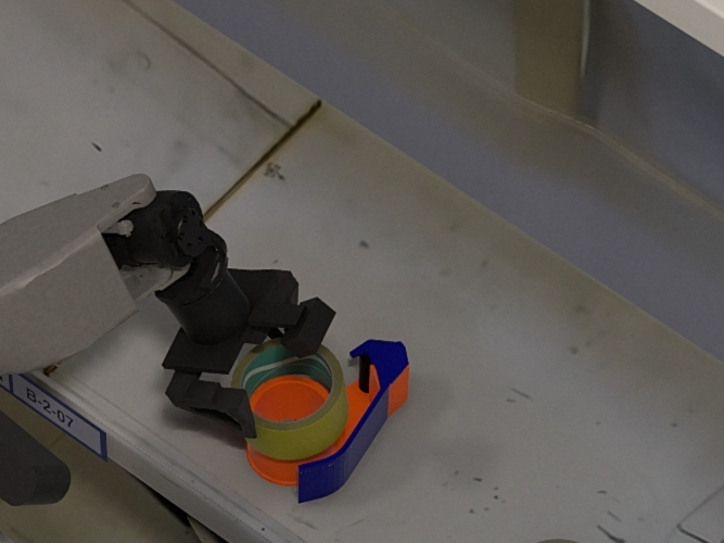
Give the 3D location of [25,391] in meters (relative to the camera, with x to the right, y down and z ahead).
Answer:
(-0.290, 0.104, 3.830)

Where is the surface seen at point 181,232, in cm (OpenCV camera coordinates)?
(-14.3, -3.1, 352.4)

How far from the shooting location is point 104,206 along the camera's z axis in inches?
138.36

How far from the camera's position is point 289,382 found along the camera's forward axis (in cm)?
372.9

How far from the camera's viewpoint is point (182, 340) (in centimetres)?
363.3

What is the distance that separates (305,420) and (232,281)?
13.8cm

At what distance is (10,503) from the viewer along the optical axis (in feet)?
9.337

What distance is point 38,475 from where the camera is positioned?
111.83 inches

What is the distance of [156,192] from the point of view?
3.535m

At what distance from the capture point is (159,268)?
356.2 cm

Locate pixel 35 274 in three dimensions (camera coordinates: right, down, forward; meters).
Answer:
(-0.256, 0.002, 3.482)

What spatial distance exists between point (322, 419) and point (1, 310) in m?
0.316

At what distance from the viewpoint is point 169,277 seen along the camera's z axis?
356.4 centimetres

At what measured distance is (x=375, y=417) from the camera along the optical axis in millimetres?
3733
